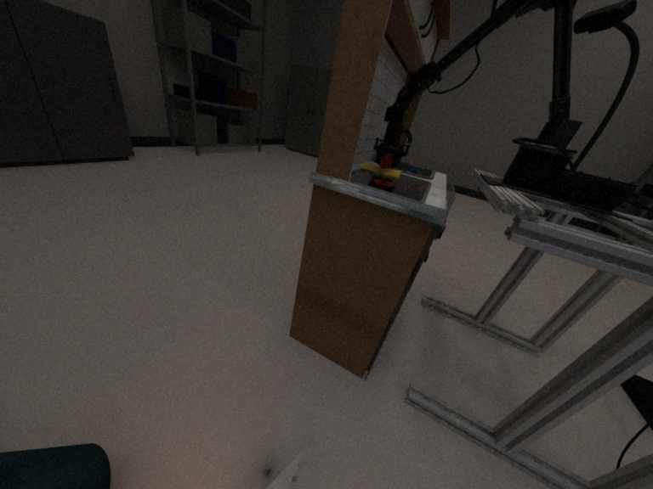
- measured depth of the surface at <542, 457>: 54 cm
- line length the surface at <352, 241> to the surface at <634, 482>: 73 cm
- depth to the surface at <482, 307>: 91 cm
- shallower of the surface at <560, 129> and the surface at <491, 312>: the surface at <560, 129>
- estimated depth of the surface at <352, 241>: 50 cm
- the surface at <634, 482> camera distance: 44 cm
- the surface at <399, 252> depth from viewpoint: 47 cm
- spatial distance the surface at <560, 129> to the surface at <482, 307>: 70 cm
